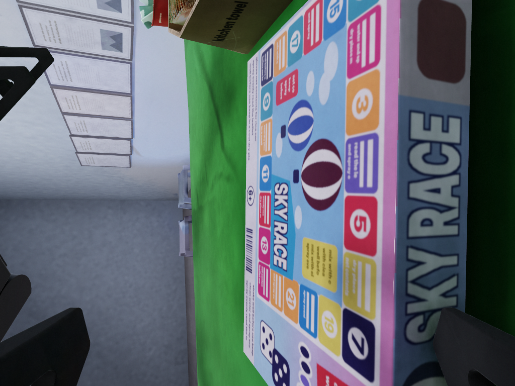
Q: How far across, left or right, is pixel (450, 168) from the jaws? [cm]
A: 5.6 centimeters right
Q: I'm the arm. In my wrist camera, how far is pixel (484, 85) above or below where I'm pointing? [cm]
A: 5.9 centimeters up
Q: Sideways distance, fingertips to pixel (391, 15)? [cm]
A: 3.6 centimeters right
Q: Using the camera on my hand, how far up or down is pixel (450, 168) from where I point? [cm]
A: 3.8 centimeters up
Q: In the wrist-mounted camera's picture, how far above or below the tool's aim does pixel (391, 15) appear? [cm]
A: 7.9 centimeters up
